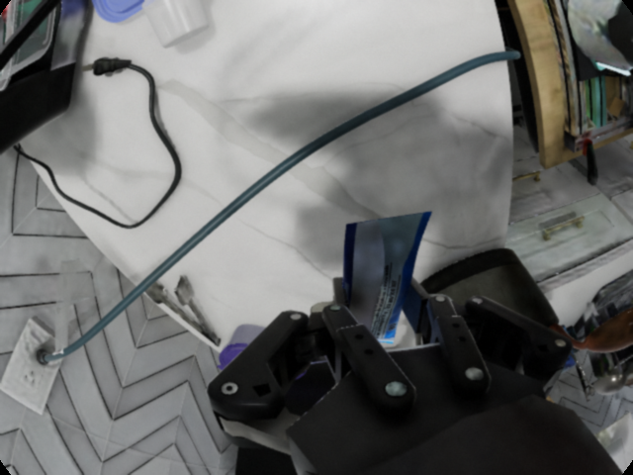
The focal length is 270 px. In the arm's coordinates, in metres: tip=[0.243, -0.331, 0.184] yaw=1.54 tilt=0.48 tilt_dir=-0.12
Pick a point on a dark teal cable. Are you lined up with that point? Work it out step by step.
Dark teal cable: pixel (400, 98)
Spot straight below the gripper: (354, 176)
Error right in the picture ≈ 0.029 m
Error up in the picture ≈ 0.093 m
Picture right, in the arm's axes = (cos(yaw), sin(yaw)) = (cos(1.54), sin(1.54)) = (0.031, 1.000)
Picture up, in the arm's axes = (-sin(yaw), cos(yaw)) = (-1.000, 0.031)
Move = error right * picture right + error up * picture up = 0.029 * (0.031, 1.000) + 0.093 * (-1.000, 0.031) = (-0.092, 0.032) m
Target = tip + move = (0.243, -0.331) + (-0.092, 0.032) = (0.151, -0.299) m
Distance to move = sqrt((-0.092)^2 + 0.032^2) = 0.097 m
Lined up (within 0.02 m)? 0.097 >= 0.02, so no
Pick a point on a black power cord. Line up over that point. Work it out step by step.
Black power cord: pixel (101, 68)
Spot straight below the gripper: (354, 176)
Error right in the picture ≈ -0.248 m
Error up in the picture ≈ 0.156 m
Picture right, in the arm's axes = (cos(yaw), sin(yaw)) = (cos(1.54), sin(1.54)) = (0.031, 1.000)
Picture up, in the arm's axes = (-sin(yaw), cos(yaw)) = (-1.000, 0.031)
Move = error right * picture right + error up * picture up = -0.248 * (0.031, 1.000) + 0.156 * (-1.000, 0.031) = (-0.164, -0.243) m
Target = tip + move = (0.243, -0.331) + (-0.164, -0.243) = (0.079, -0.574) m
Distance to move = sqrt((-0.164)^2 + (-0.243)^2) = 0.293 m
Lined up before moving (within 0.02 m)? 0.293 >= 0.02, so no
